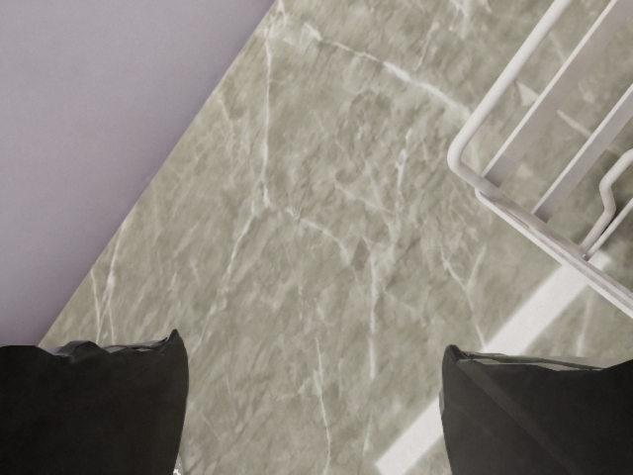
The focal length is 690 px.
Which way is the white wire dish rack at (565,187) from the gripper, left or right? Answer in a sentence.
The side of the gripper that the white wire dish rack at (565,187) is on is the right.
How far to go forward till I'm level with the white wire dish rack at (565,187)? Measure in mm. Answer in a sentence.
Depth-wise, along the approach, the white wire dish rack at (565,187) lies in front of the fingers by 197 mm.
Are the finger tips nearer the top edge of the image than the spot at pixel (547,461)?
Yes.
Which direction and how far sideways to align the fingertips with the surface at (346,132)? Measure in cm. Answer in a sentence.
The left-right offset of the surface at (346,132) with respect to the end effector is 2.4 cm right.
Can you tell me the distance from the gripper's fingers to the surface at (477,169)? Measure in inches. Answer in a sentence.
Measured from the fingertips, the surface at (477,169) is 13.0 in away.
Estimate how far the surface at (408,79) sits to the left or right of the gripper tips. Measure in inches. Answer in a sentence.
I need to move sideways to line up with the surface at (408,79), and the move is 2.6 in right.
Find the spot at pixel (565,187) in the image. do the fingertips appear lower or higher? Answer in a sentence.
In the image, the fingertips appear lower than the spot at pixel (565,187).
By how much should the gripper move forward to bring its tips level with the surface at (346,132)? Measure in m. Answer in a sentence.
Along where the gripper points, the separation between its tips and the surface at (346,132) is 0.382 m.
